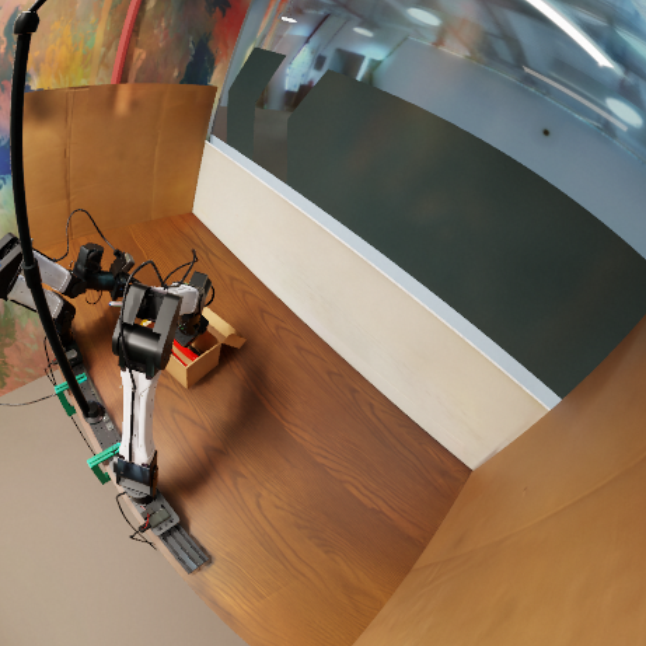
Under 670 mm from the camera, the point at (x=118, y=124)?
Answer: nope
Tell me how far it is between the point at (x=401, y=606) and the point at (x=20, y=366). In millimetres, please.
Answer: approx 1879 mm
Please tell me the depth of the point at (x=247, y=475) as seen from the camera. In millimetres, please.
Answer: 796 mm, roughly.
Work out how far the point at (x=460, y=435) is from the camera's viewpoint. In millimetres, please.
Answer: About 976 mm.
